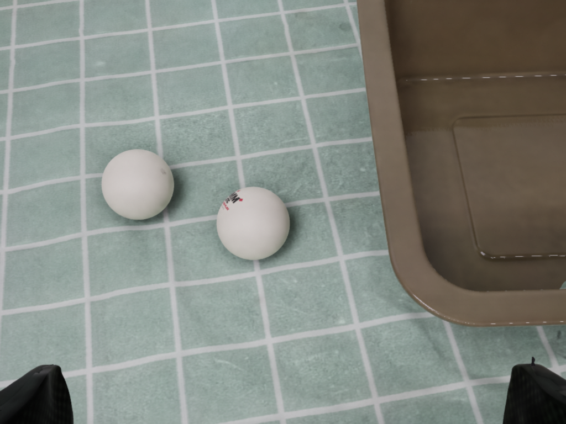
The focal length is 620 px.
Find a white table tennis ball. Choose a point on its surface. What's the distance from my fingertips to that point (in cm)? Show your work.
Where the fingertips would meet: pixel (295, 400), depth ≈ 11.9 cm
White table tennis ball: pixel (264, 233), depth ≈ 32.4 cm
Ahead = object depth − fingertip depth = 32.4 − 11.9 = 20.5 cm
Right of the fingertips ≈ -1.2 cm
Down from the fingertips ≈ -2.5 cm
Distance = √(ahead² + right² + down²) = √(20.5² + (-1.2)² + (-2.5)²) = 20.7 cm
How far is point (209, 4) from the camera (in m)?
0.452
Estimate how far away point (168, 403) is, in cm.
31.2
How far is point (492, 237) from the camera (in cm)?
35.5
